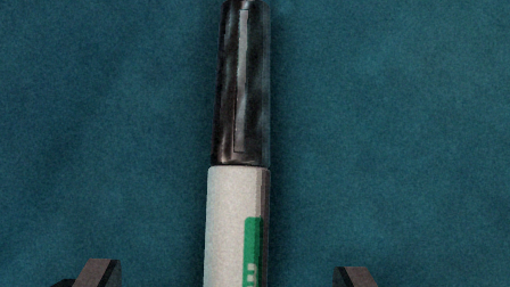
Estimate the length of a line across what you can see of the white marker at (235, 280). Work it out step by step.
True size ≈ 1.6 cm
Edges: (203, 279), (267, 281)
Apparent size = √((267 − 203)² + (281 − 279)²) = 64 px
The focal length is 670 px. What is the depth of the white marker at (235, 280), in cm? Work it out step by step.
Distance from the camera = focal length × true size / apparent size = 670 × 1.6 / 64 = 16.8 cm
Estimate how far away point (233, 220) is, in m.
0.164
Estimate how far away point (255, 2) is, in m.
0.175
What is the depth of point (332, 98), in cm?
18.5
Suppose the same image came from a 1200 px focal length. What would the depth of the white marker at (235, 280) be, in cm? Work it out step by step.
Distance from the camera = focal length × true size / apparent size = 1200 × 1.6 / 64 = 30.0 cm
